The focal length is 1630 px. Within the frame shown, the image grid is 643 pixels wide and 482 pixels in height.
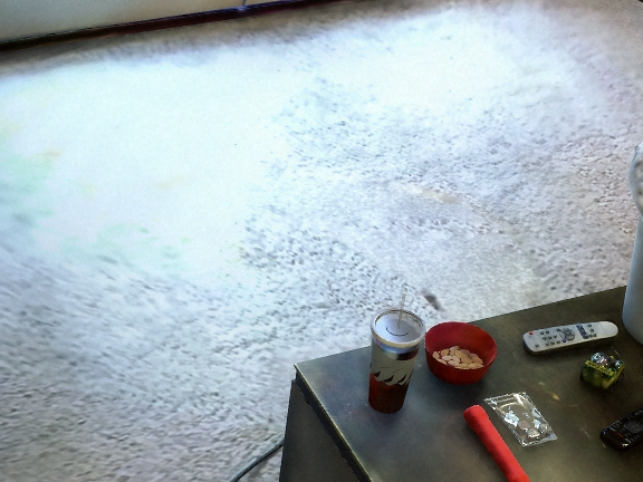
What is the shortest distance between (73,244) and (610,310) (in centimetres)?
119.4

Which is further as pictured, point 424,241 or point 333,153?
point 333,153

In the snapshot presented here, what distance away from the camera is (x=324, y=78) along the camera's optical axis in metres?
4.062

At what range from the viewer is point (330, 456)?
8.347 ft

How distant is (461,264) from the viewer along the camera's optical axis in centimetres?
350.7

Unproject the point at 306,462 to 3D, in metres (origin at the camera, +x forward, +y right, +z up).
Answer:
(2.641, -0.024, -0.358)

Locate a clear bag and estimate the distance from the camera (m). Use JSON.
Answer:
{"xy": [510, 411], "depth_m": 2.558}

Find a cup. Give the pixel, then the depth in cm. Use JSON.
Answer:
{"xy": [395, 364], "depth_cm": 246.3}

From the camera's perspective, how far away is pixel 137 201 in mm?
3567

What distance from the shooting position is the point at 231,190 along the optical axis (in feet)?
11.944

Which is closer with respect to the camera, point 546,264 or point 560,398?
point 560,398

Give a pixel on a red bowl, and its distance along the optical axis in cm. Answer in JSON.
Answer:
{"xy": [451, 330], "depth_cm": 266.6}

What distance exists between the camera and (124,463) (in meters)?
2.942

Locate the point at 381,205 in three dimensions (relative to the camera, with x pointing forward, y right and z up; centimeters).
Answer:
(365.0, 13.3, 7.9)

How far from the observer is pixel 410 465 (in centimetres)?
245.4

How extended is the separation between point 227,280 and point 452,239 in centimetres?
52.8

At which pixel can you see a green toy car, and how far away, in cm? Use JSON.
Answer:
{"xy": [610, 369], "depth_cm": 261.2}

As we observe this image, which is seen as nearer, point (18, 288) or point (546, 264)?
point (18, 288)

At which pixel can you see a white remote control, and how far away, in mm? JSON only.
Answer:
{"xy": [536, 346], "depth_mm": 2677}

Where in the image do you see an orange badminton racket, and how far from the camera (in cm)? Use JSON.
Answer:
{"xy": [504, 461], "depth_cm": 245.0}

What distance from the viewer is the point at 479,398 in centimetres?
259.0

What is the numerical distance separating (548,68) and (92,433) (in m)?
1.781

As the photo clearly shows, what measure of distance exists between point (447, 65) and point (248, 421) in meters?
1.444
